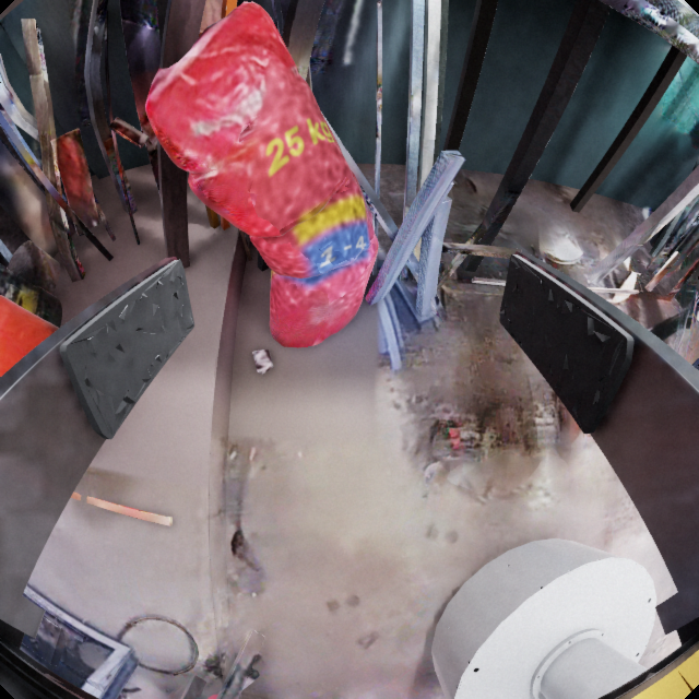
What vertical jog, in the gripper's frame, puts the fingertips in line with pixel (226, 156)?
Options: 6.2 centimeters up | 6.2 centimeters down
=> 6.2 centimeters up
Please estimate how far pixel (226, 156) lies ahead of the gripper tips along its pointing axis.
Options: 36.8 centimeters | 18.1 centimeters
=> 36.8 centimeters
As seen by the hand camera, should the hand move up or down to line up on pixel (240, 181)?
Options: down | up
=> up
Would lining up on pixel (326, 196) mean heading right?
Options: Yes | No
=> No
Do I correct left or right to get aligned with pixel (226, 156)?
Options: right | left
=> left
How much more forward travel do the fingers need to be level with pixel (326, 196)?
Options: 26.1 centimeters | 43.4 centimeters | 9.4 centimeters | 15.7 centimeters
=> 43.4 centimeters
would 20 centimeters of forward travel leave the gripper short of pixel (240, 181)
Options: No | Yes
=> Yes
How far to the side of the end effector does pixel (240, 181) lie?
Options: 14.6 centimeters left | 14.6 centimeters right
=> 14.6 centimeters left
